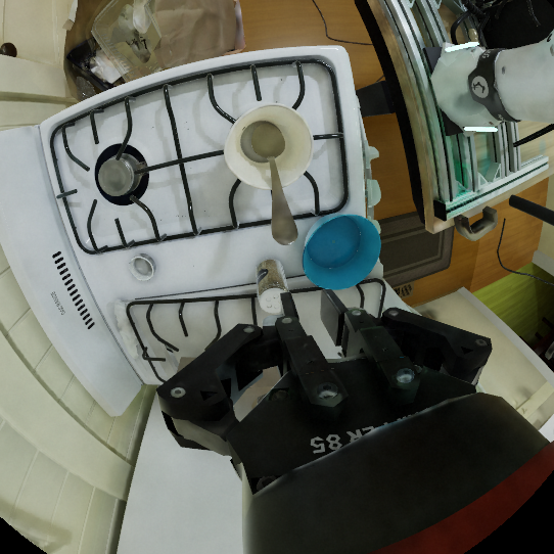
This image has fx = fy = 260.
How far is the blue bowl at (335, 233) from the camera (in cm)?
40.2
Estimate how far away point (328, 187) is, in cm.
39.1
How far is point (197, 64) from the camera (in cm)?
29.4
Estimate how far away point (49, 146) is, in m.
0.320
